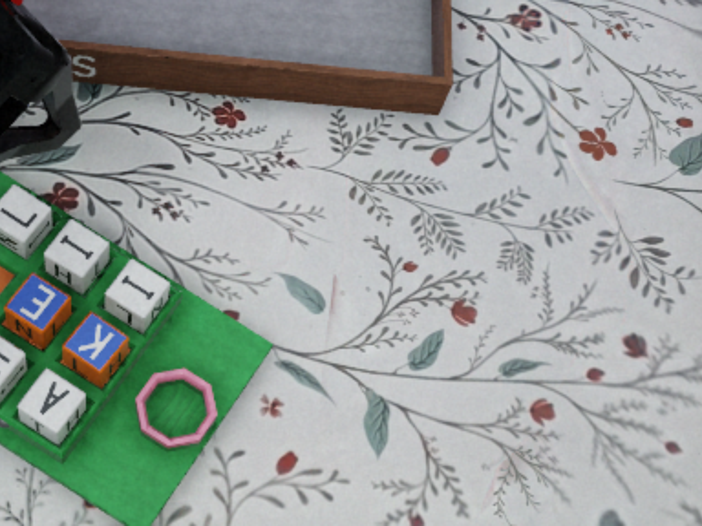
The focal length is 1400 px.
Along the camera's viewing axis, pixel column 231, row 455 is twenty-four inches out.
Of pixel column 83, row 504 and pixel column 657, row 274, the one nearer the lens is pixel column 83, row 504.
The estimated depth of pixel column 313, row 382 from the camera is twenty-four inches.
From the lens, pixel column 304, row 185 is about twenty-six inches away.
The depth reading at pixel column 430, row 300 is twenty-five inches.
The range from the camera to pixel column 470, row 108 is twenty-seven inches.
